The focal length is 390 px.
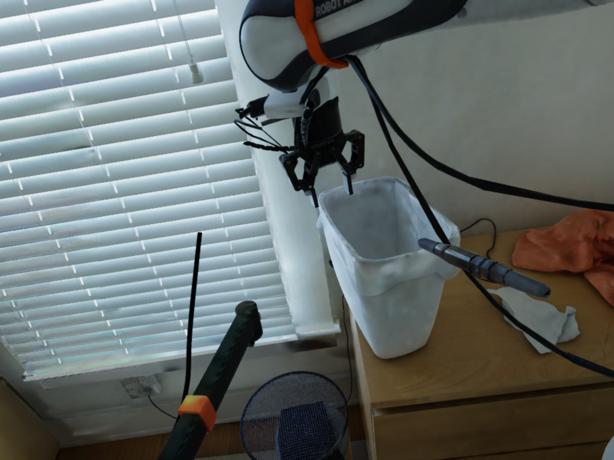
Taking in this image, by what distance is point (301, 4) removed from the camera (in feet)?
1.086

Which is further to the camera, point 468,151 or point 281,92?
point 468,151

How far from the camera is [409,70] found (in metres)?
0.892

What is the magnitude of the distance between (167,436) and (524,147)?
162.8cm

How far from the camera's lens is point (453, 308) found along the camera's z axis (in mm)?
902

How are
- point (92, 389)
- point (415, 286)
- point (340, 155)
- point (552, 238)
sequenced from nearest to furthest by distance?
point (340, 155) → point (415, 286) → point (552, 238) → point (92, 389)

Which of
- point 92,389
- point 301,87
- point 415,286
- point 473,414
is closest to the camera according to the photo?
point 301,87

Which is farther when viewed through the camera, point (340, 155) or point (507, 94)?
point (507, 94)

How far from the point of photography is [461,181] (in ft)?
3.480

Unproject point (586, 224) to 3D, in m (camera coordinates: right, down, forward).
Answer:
(0.651, -0.013, 0.902)

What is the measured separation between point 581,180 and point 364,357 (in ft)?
2.657

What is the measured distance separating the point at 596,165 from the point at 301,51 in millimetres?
1058

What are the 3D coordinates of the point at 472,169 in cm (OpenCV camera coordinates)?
(44.6, -16.2, 104.3)

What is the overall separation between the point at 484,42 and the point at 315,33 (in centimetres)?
69.7

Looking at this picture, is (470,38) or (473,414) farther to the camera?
(470,38)

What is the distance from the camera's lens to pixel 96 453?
1.531 meters

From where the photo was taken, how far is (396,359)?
2.653 ft

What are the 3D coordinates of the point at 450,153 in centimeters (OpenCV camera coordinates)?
(37.5, -20.1, 101.1)

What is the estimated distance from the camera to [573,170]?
1065 mm

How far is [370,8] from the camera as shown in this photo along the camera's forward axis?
306mm

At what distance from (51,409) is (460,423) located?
58.84 inches

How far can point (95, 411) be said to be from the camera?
1495 millimetres

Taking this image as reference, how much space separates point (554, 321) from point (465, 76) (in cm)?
57.7
